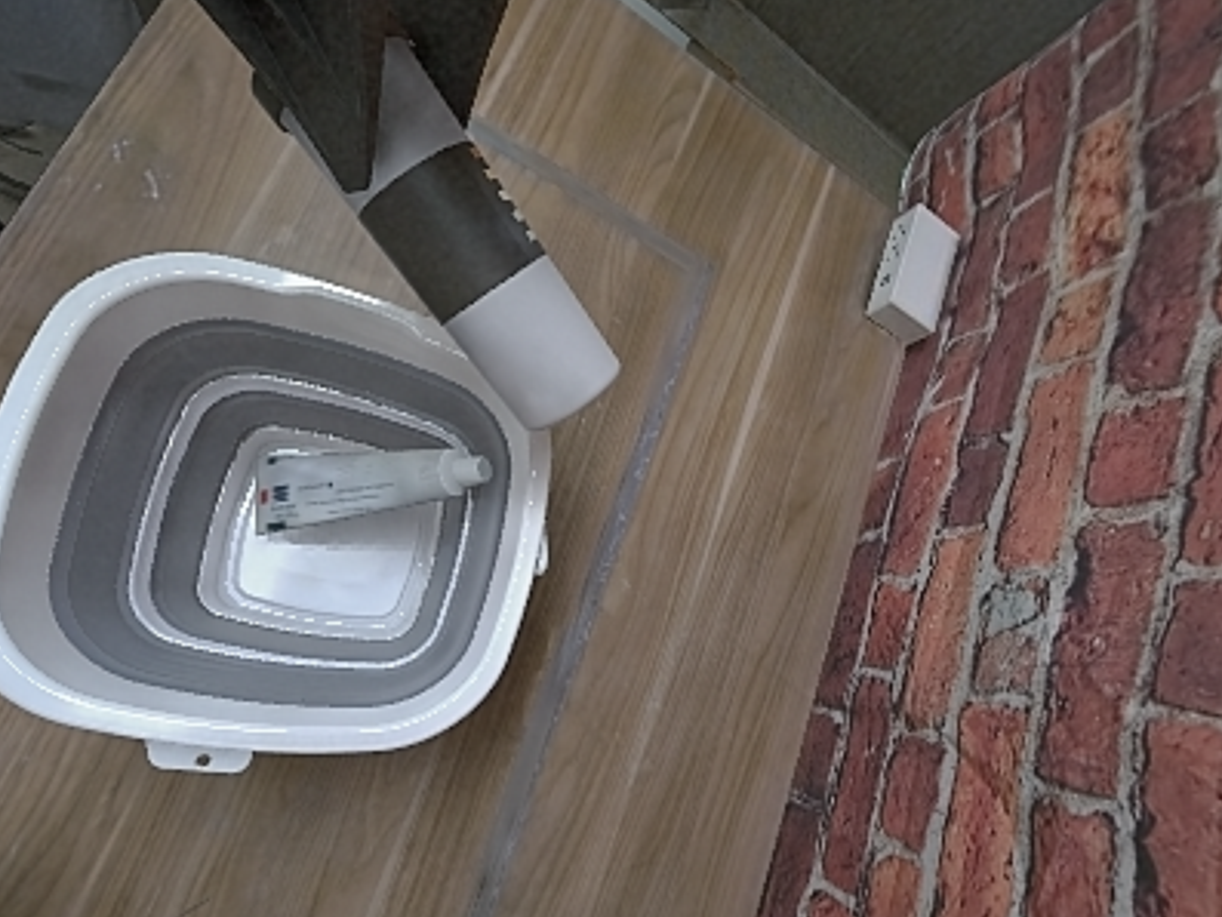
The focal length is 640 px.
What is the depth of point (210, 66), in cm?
49.4
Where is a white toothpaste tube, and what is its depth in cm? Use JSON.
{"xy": [417, 478], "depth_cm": 41.6}
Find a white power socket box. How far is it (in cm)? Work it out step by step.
Position in the image: (915, 300)
Edge pixels: (895, 335), (930, 212)
Size in pixels = √((930 - 895)² + (335 - 212)²) = 128 px
Actual size ≈ 14.7 cm
Distance = focal length · actual size / size in pixels = 640 · 14.7 / 128 = 73.5 cm
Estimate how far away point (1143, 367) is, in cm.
50.0
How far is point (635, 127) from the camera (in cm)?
64.9
